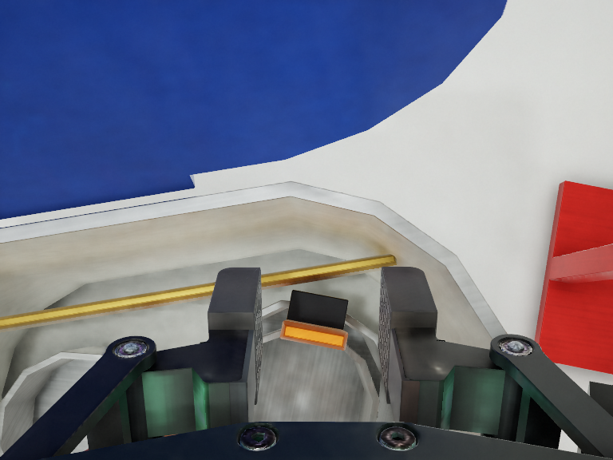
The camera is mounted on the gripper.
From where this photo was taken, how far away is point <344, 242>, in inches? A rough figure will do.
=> Roughly 8 inches.
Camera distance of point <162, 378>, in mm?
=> Roughly 106 millimetres.
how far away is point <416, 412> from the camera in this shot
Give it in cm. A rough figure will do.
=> Roughly 10 centimetres.
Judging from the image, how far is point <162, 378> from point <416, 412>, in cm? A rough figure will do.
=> Roughly 4 centimetres.
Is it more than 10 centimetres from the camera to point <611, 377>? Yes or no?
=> Yes.
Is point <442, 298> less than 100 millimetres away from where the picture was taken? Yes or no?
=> No.
